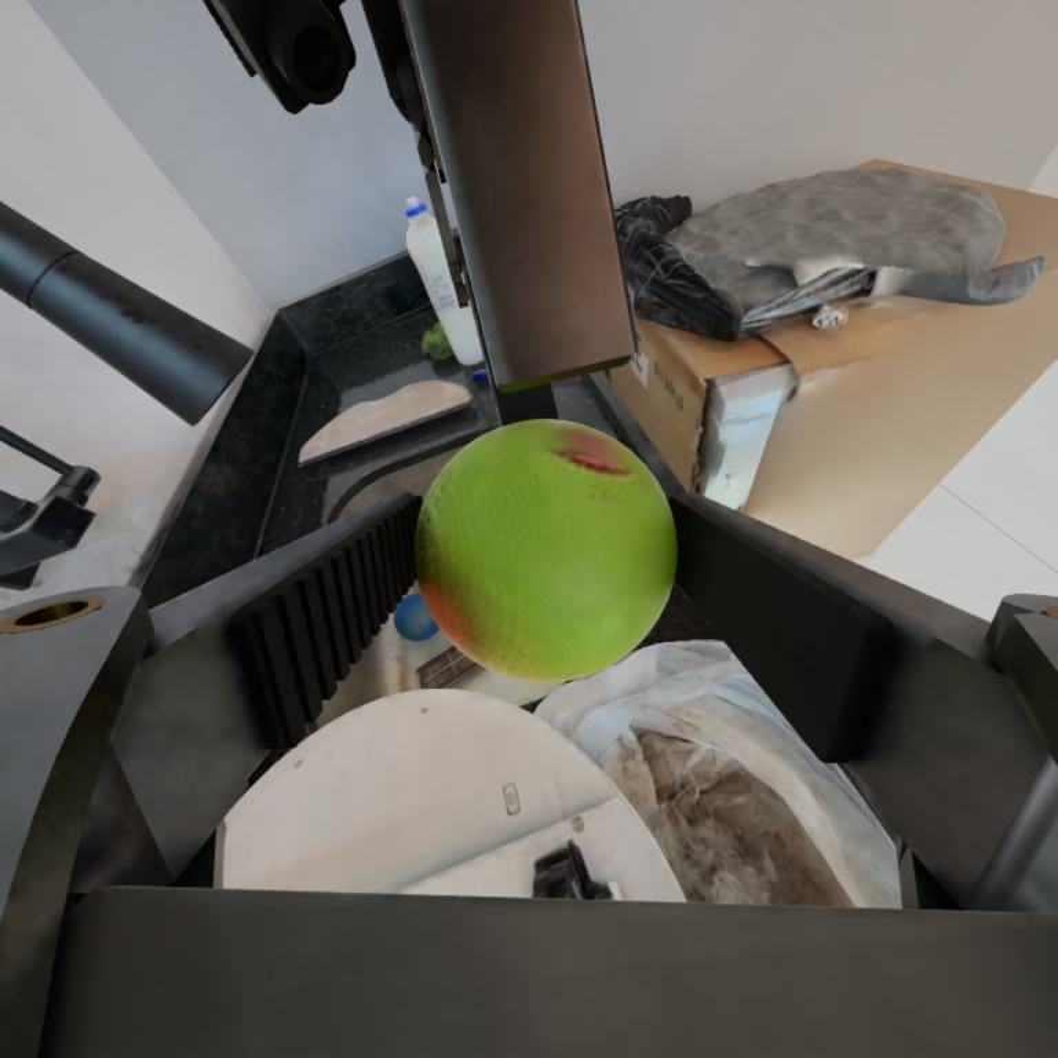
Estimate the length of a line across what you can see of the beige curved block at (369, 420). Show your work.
Actual span ≈ 27.9 cm
Endpoints: (304, 444), (464, 386)
Apparent span = √((464 − 304)² + (444 − 386)²) = 170 px
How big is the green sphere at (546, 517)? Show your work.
Actual span ≈ 5.9 cm
Endpoints: (546, 418), (546, 681)
Apparent span = 681 − 418 = 263 px
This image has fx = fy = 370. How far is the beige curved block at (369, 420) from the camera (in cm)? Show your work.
Depth = focal length × actual span / apparent span = 370 × 27.9 / 170 = 60.7 cm
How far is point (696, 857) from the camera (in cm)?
20.6
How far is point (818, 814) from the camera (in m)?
0.211
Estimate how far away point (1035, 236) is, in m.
0.536
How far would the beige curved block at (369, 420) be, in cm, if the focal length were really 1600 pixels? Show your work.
Depth = focal length × actual span / apparent span = 1600 × 27.9 / 170 = 262.6 cm
